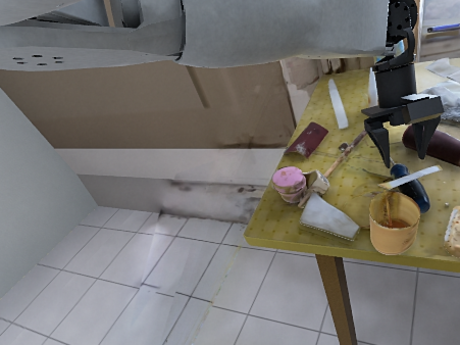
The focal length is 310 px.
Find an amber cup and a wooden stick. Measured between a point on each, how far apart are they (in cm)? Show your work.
Amber cup: at (402, 213), depth ≈ 48.1 cm
Wooden stick: at (349, 148), depth ≈ 66.5 cm
Offset across the image ≈ 13.7 cm
Depth offset = 66.5 - 48.1 = 18.4 cm
Straight-line distance = sqrt(offset across the image^2 + depth offset^2) = sqrt(13.7^2 + 18.4^2) = 22.9 cm
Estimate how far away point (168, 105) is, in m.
1.396
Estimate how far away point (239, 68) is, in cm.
113.9
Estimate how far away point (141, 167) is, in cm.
183.4
